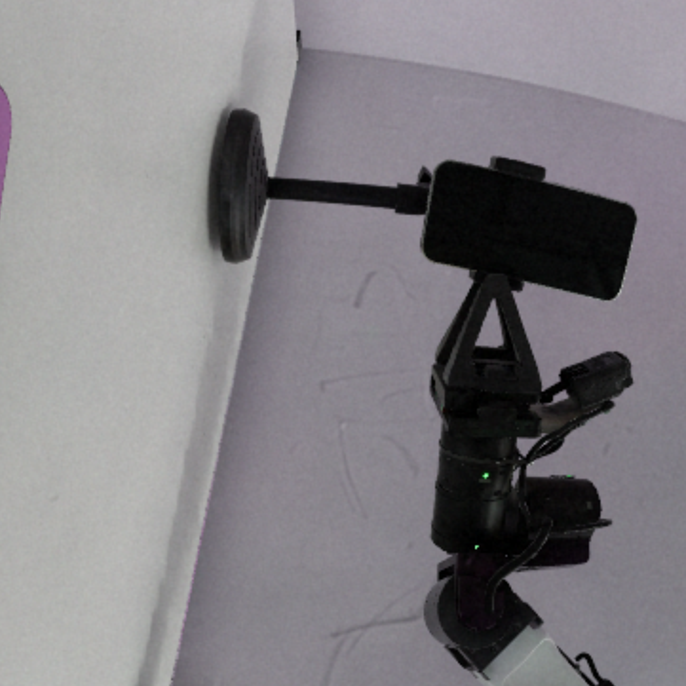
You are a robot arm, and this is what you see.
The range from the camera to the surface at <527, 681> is 48.5 centimeters.
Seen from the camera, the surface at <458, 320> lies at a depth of 53.4 centimeters.
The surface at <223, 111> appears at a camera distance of 49.8 centimeters.
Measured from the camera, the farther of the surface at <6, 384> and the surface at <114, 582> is the surface at <114, 582>.
